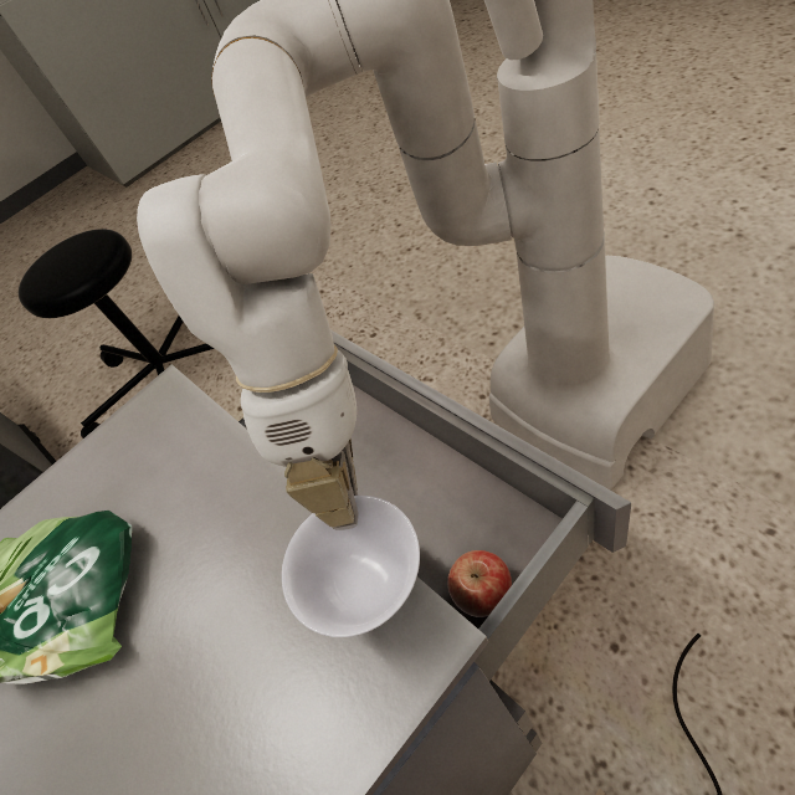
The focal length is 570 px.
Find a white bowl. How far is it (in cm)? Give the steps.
Location: (318, 575)
Edge pixels: (284, 595), (418, 540)
Span in the image = √((418 − 284)² + (595 − 540)²) = 145 px
Physical span ≈ 12.2 cm
Depth = focal length × physical span ÷ span in the image = 570 × 12.2 ÷ 145 = 48.0 cm
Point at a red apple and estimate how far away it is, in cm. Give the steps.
Location: (488, 586)
Edge pixels: (458, 606), (496, 556)
Span in the image = √((496 − 458)² + (606 − 556)²) = 63 px
Physical span ≈ 7.7 cm
Depth = focal length × physical span ÷ span in the image = 570 × 7.7 ÷ 63 = 69.7 cm
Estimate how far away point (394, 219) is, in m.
2.278
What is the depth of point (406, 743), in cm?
47.5
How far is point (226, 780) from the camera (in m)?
0.488
